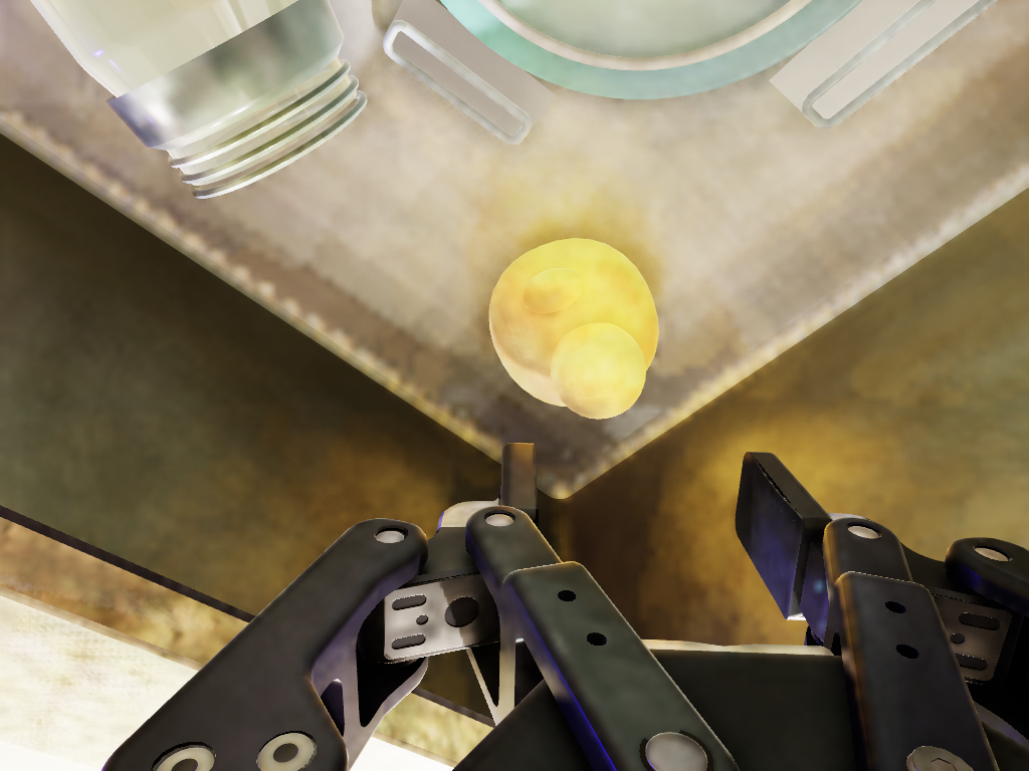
Measured across, the rubber duck seen at column 585, row 335 comes to seven centimetres.
Of the two, the clear bottle seen at column 193, row 82 and the rubber duck seen at column 585, row 335, the farther is the rubber duck.
